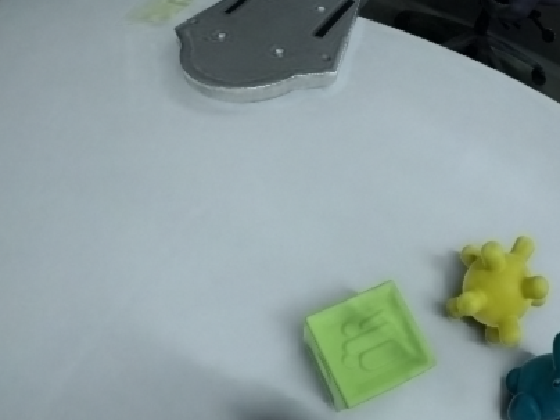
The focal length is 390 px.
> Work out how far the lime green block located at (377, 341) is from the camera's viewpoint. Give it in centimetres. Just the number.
19.2
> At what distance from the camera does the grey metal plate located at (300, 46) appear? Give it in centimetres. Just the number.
37.1
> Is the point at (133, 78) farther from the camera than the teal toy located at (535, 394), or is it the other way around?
point at (133, 78)
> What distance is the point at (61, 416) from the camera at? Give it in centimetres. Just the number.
21.9
